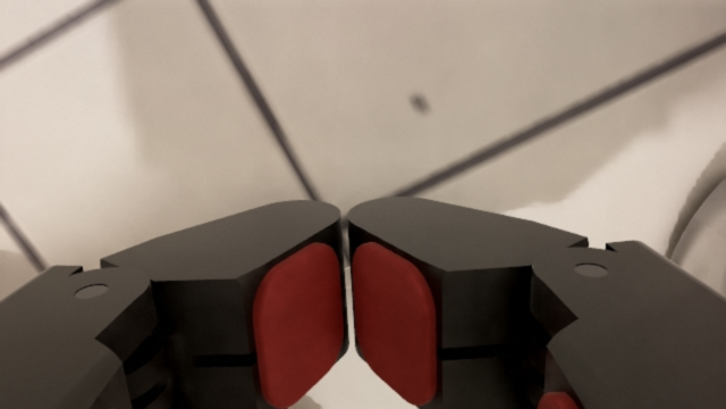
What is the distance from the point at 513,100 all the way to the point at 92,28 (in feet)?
0.45

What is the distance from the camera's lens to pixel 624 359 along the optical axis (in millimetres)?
83

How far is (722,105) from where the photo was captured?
197mm

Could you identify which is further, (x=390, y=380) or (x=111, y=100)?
(x=111, y=100)

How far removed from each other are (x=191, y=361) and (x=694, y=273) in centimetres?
16.1

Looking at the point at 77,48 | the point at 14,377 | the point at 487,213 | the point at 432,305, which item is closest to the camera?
the point at 14,377

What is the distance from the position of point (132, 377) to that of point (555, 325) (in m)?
0.08

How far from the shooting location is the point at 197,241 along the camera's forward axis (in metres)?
0.14

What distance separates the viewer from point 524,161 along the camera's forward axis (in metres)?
0.20

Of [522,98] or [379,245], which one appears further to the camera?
[522,98]

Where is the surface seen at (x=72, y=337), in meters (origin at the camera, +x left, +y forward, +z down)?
(0.047, 0.096, 0.022)

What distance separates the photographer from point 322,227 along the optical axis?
0.465 ft

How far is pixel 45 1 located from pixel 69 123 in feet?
0.12

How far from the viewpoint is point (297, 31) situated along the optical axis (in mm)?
187

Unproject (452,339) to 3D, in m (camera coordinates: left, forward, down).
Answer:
(-0.018, 0.121, 0.027)

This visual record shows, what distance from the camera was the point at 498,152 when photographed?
7.93 inches

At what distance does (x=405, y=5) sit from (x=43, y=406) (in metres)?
0.15

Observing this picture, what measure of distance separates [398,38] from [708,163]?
115mm

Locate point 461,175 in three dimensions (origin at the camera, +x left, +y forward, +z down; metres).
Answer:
(-0.034, 0.204, -0.010)

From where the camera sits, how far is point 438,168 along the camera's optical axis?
20.3 centimetres

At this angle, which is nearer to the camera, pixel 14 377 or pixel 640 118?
pixel 14 377

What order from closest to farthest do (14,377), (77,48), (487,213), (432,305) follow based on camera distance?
(14,377)
(432,305)
(487,213)
(77,48)

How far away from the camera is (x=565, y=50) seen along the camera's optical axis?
0.19m
